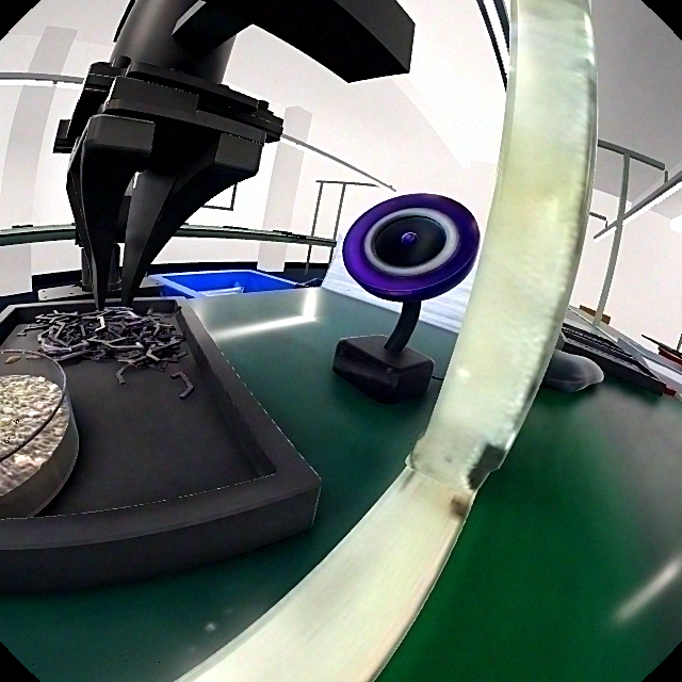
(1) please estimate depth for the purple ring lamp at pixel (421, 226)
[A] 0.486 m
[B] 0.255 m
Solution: [B]
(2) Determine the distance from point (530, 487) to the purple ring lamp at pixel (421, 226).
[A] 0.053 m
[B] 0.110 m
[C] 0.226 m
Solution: [C]
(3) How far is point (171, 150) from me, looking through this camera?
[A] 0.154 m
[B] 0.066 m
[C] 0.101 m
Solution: [C]
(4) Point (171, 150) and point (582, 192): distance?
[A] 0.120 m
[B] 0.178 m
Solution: [B]
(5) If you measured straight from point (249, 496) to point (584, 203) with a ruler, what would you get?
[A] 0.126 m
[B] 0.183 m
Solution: [B]
